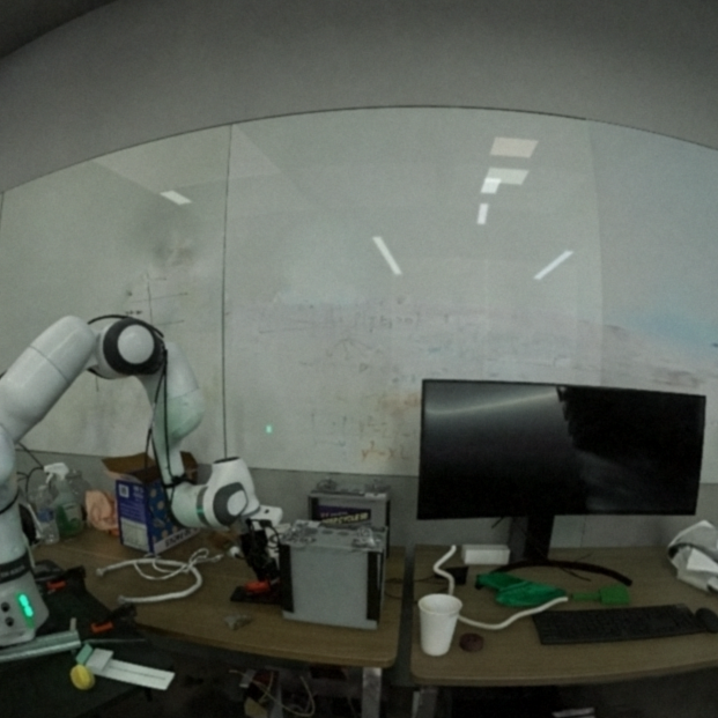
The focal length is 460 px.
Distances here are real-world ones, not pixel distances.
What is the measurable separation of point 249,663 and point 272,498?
2.433 feet

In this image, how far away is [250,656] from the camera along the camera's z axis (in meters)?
1.485

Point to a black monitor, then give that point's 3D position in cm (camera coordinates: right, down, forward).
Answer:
[575, 436], at (58.1, 19.0, 112.1)

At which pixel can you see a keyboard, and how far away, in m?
(612,626), 0.814 m

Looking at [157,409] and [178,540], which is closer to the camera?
[157,409]

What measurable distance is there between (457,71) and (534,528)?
59.82 inches

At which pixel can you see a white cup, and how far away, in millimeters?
(436, 627), 782 millimeters

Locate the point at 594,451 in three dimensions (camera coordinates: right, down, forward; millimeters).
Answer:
(644, 230, 1112)

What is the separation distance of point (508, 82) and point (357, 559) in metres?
1.545

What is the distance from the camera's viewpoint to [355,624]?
894 mm

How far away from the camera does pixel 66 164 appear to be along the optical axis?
1567mm

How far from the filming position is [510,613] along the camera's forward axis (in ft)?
3.092

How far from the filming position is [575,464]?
1.118 metres

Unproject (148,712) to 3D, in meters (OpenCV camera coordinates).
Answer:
(-0.745, 1.213, 1.132)

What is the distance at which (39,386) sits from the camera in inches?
25.14

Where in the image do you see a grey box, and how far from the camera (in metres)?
[335, 567], 0.901 metres

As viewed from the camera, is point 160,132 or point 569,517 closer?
point 569,517

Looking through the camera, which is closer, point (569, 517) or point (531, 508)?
point (531, 508)

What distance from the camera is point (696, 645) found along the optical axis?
693 mm

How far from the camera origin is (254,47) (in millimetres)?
1454

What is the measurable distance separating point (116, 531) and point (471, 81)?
1.964 metres
